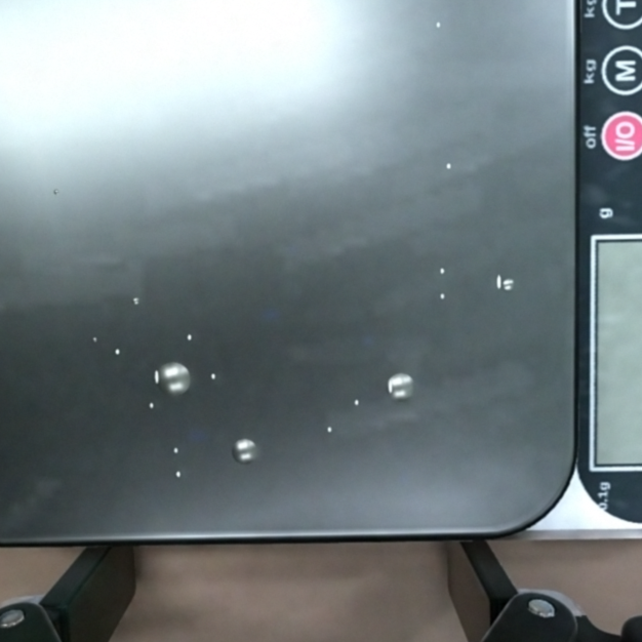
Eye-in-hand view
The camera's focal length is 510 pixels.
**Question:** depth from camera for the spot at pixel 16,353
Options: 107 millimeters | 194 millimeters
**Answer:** 107 millimeters

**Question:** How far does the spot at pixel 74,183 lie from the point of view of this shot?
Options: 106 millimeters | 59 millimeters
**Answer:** 106 millimeters

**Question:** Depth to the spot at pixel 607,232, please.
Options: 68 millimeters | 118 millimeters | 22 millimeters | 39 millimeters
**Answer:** 118 millimeters

